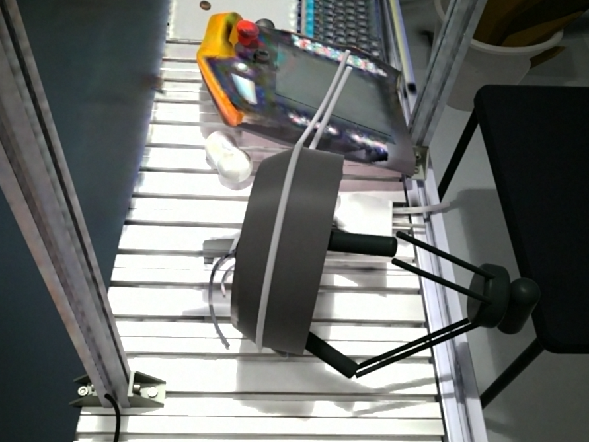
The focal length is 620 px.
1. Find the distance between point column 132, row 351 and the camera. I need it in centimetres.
68.1
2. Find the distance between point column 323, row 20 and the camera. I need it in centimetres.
102.1
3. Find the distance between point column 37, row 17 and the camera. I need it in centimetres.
99.1
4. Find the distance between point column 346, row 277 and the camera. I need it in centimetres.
76.3
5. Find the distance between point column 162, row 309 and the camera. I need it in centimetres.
71.4
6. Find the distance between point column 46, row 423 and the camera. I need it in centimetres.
62.1
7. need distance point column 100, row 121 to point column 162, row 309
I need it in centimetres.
31.6
